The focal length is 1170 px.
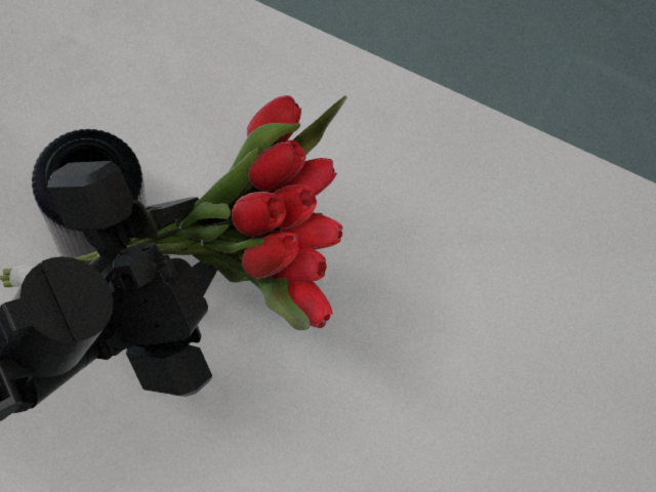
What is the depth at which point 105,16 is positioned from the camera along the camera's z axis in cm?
126.5

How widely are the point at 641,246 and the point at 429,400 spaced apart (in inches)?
11.26

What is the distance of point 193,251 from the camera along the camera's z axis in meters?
0.90

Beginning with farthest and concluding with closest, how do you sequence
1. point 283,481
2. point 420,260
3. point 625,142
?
point 625,142, point 420,260, point 283,481

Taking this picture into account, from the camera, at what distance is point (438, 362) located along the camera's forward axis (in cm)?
118.1

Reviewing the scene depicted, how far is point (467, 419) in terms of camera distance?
1.17 metres

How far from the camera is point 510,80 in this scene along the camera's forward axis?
2.12 meters

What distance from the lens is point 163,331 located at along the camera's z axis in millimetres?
801

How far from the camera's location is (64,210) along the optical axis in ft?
2.73

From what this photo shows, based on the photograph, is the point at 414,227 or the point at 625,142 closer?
the point at 414,227

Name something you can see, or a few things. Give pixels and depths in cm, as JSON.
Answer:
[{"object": "red flowers", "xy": [273, 195], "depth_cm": 83.0}]

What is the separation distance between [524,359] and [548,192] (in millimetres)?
186

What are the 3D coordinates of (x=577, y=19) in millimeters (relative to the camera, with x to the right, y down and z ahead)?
(466, -422, 2174)

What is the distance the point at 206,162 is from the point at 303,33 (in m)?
0.18

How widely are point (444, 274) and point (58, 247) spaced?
1.277ft

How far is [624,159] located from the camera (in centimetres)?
209.5

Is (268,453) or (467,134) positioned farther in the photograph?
(467,134)

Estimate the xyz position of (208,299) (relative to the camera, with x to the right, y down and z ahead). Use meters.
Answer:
(-0.120, 0.054, 1.180)
